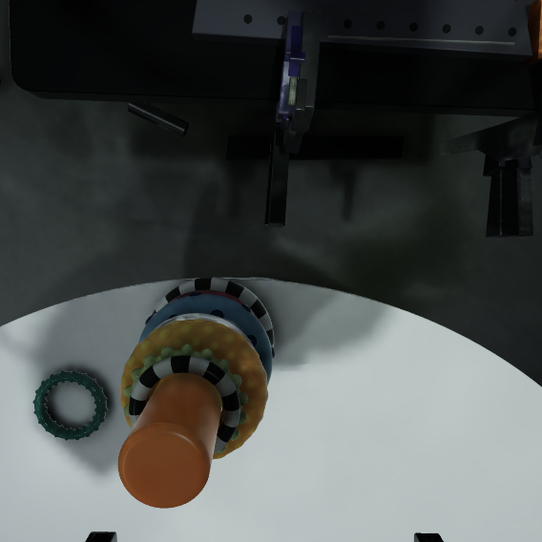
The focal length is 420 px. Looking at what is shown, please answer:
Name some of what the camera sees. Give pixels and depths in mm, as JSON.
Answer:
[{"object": "striped ring", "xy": [208, 372], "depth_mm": 219}, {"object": "orange rod", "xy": [162, 449], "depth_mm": 173}, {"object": "dark green ring", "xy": [62, 434], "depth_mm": 356}]

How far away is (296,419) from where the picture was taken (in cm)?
37.3

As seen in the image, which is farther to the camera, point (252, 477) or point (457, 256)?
point (457, 256)

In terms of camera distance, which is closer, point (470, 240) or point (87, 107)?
point (87, 107)

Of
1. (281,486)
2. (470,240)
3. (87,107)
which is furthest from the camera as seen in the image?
(470,240)

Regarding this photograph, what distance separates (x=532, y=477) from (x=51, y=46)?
546 mm

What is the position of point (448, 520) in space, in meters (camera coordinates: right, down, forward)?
(0.163, 0.230, 0.389)

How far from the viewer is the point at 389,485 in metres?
0.383

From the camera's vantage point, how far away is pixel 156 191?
1330mm

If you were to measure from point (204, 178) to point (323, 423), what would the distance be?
107.6 centimetres

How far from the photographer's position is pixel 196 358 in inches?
8.72

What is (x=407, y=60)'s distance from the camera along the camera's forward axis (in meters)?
0.335

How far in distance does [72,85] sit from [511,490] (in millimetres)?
511

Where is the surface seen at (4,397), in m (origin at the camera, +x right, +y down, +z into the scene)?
(-0.234, 0.111, 0.363)

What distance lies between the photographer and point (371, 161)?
4.396ft

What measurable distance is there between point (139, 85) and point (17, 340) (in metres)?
0.235

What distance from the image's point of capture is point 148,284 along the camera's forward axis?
0.355 m

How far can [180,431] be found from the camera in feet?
0.566
